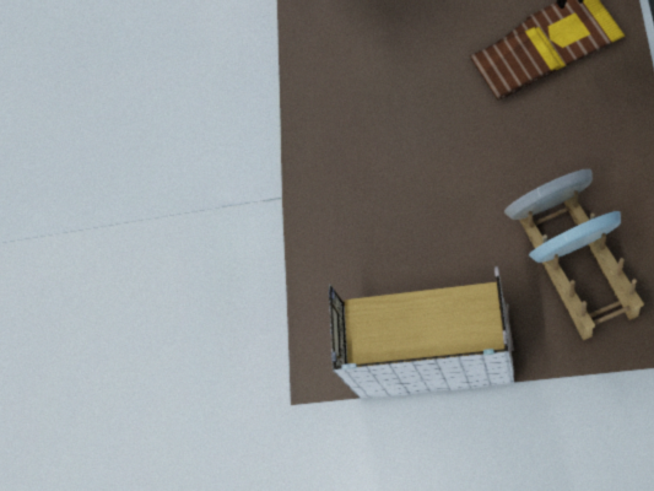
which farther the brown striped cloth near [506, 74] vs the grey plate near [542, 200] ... The brown striped cloth
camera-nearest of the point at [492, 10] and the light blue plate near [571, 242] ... The light blue plate near [571, 242]
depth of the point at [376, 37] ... 7.1 ft
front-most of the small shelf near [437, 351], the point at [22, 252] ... The small shelf near [437, 351]
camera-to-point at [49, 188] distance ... 7.3 ft
